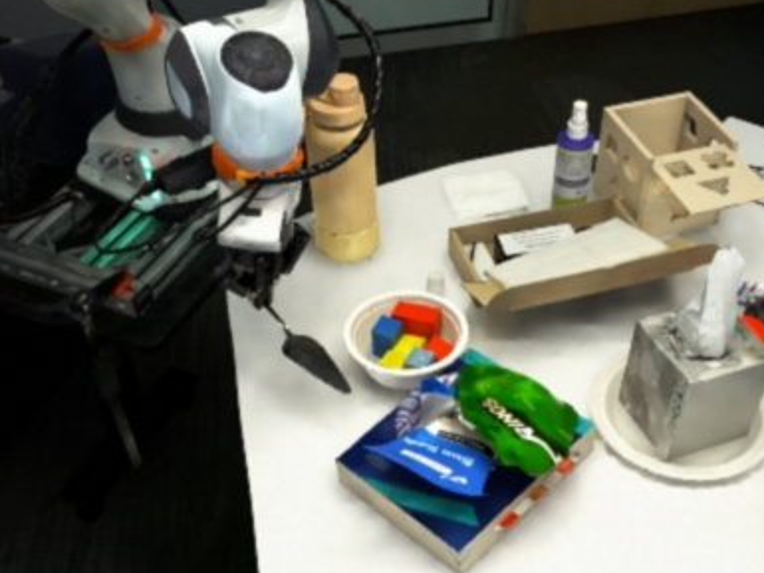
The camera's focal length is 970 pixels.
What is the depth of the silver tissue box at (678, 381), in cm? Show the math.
True span ≈ 15.7 cm
Edge pixels: (625, 369), (760, 401)
Span in pixels = √((760 − 625)² + (401 − 369)²) = 139 px
Distance = focal length × true span ÷ span in pixels = 970 × 15.7 ÷ 139 = 109.6 cm
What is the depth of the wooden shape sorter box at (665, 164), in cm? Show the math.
True span ≈ 21.8 cm
Edge pixels: (593, 181), (735, 149)
Span in pixels = √((735 − 593)² + (181 − 149)²) = 146 px
Distance = focal length × true span ÷ span in pixels = 970 × 21.8 ÷ 146 = 144.8 cm
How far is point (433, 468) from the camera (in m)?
1.003
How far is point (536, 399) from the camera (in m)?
1.044
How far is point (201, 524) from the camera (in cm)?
204.1
